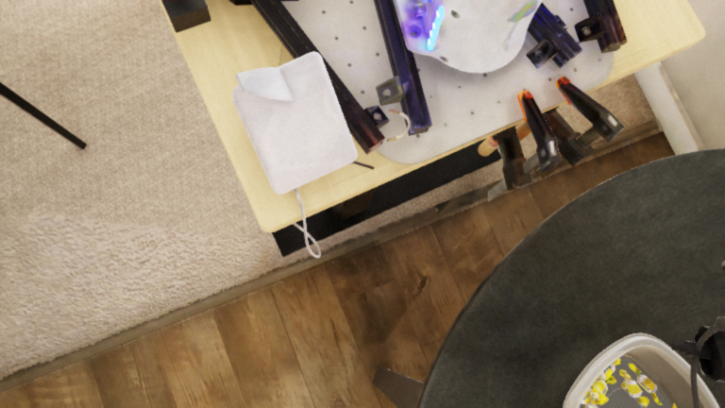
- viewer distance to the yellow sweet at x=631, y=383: 27.6 inches.
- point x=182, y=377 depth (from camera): 53.4 inches.
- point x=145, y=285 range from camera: 54.8 inches.
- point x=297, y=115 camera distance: 23.1 inches.
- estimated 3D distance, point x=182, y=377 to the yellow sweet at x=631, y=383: 40.5 inches.
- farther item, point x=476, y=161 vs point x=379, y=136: Point x=476, y=161.
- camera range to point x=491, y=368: 27.5 inches.
